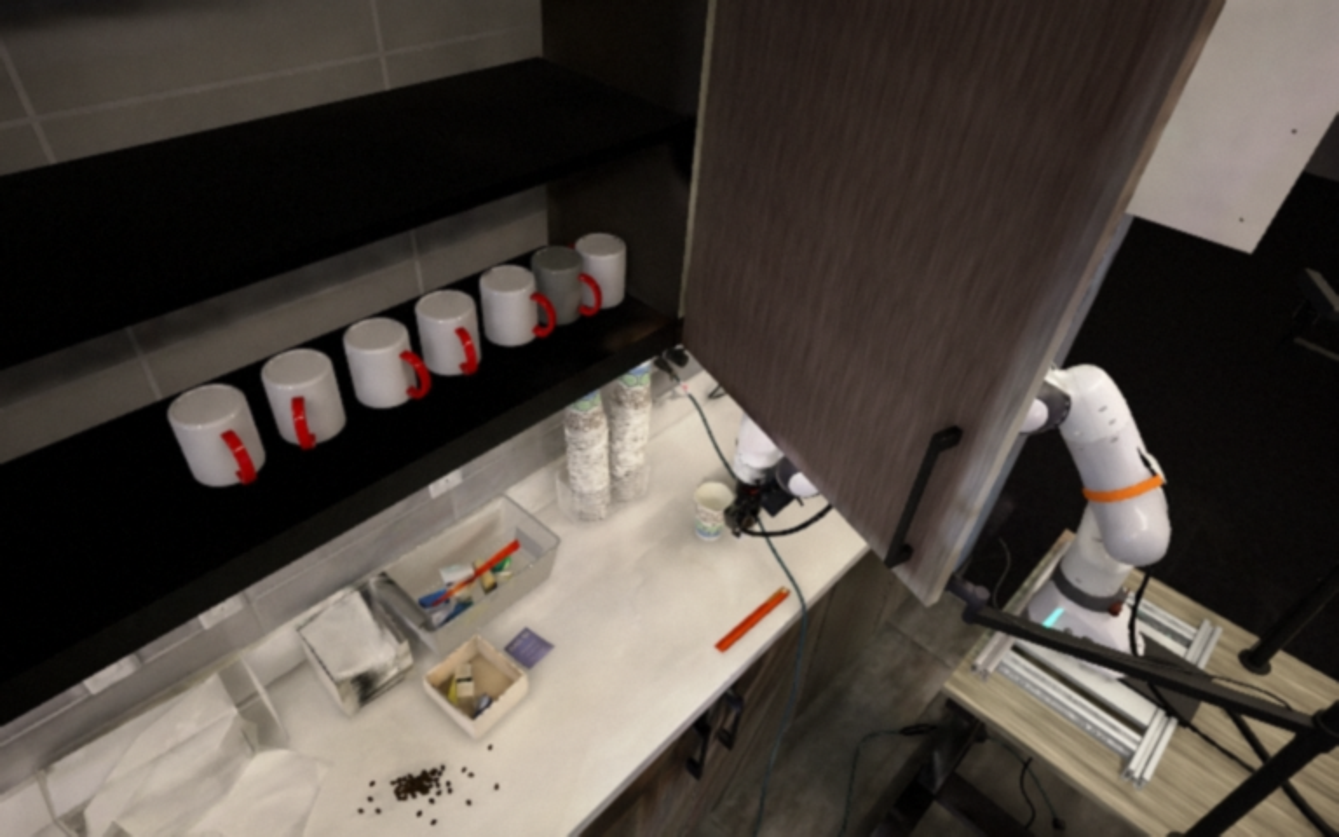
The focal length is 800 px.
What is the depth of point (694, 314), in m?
1.274
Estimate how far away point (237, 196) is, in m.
0.831
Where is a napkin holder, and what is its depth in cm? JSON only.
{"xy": [347, 703], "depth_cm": 141.2}
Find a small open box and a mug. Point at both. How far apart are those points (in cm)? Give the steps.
Small open box: at (502, 675), depth ~ 151.8 cm
Mug: at (384, 342), depth ~ 104.8 cm
Offset across the image ~ 59.3 cm
Depth offset = 151.8 - 104.8 = 47.0 cm
Total distance = sqrt(offset across the image**2 + depth offset**2) = sqrt(59.3**2 + 47.0**2) = 75.7 cm
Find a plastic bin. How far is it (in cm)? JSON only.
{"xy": [485, 536], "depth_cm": 173.3}
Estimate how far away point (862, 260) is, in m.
0.897
